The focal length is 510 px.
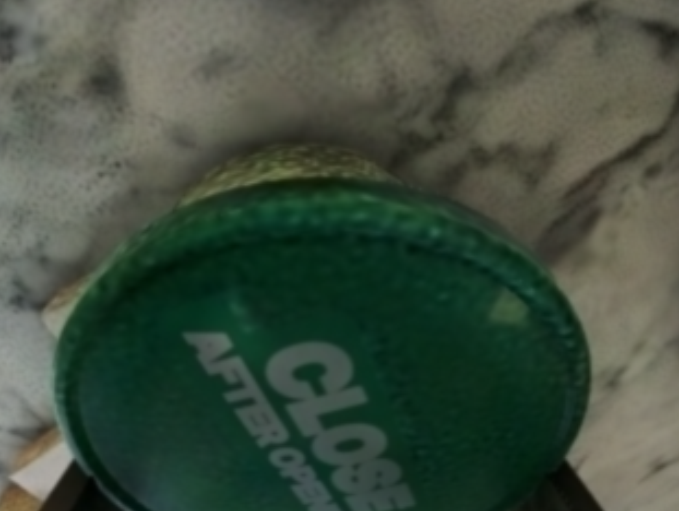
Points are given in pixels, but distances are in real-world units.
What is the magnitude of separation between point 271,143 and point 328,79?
2.2 centimetres

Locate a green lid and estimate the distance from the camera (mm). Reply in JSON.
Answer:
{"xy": [444, 354], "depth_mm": 66}

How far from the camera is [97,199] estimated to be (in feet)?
0.430

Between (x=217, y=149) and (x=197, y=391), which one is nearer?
(x=197, y=391)

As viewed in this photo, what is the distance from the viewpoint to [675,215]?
0.477ft

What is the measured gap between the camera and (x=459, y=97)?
0.125m

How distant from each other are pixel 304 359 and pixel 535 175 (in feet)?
0.327

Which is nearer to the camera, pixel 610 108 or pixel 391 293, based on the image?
pixel 391 293

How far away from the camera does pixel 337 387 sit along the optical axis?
6.8 cm

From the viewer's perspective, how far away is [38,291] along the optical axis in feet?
0.473

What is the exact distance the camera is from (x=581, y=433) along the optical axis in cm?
19.2

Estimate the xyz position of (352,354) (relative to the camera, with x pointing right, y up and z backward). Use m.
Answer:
(0.002, -0.013, -0.065)

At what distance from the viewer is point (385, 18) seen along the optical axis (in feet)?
0.375

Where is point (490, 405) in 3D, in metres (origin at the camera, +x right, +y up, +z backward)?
(0.023, -0.022, -0.072)

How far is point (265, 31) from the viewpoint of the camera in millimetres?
114

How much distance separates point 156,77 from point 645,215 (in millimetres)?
151

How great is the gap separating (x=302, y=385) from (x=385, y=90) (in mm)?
82
